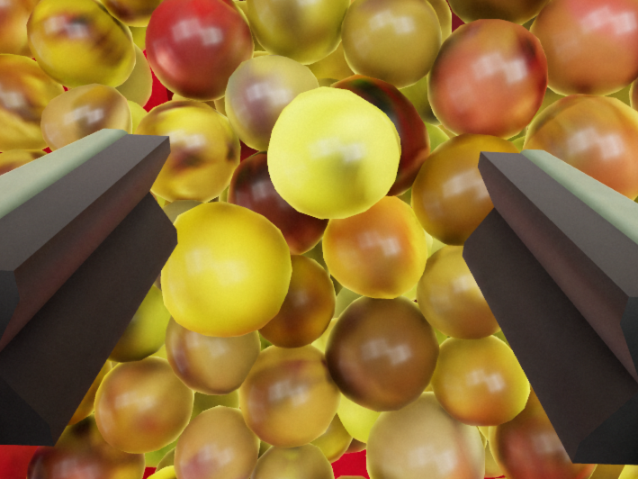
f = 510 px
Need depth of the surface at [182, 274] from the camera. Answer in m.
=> 0.127 metres
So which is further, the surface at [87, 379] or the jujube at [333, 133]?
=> The jujube at [333, 133]
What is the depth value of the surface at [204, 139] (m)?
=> 0.158 metres
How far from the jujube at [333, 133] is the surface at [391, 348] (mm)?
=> 70 millimetres
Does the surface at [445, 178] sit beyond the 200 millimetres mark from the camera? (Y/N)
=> N
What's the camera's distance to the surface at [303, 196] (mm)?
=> 125 millimetres
